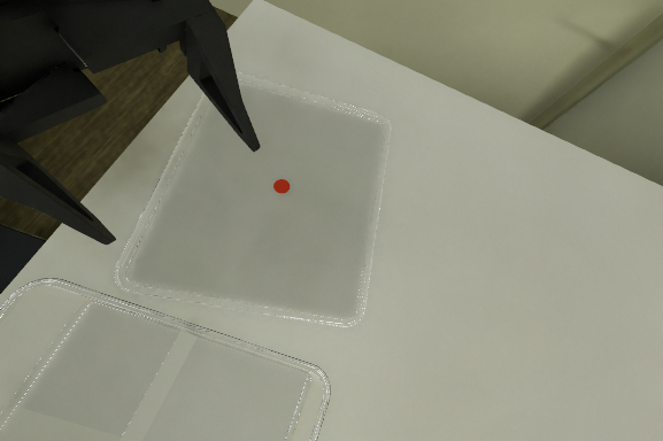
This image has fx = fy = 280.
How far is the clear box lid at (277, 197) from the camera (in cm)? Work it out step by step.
Actual size ≈ 25.4 cm
Endpoints: (159, 178), (379, 214)
Apparent size = √((379 − 159)² + (214 − 178)²) = 223 px
Depth = focal length × actual size / apparent size = 280 × 25.4 / 223 = 31.9 cm
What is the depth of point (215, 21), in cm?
16.1
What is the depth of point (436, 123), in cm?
45.4
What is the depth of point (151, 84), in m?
1.168
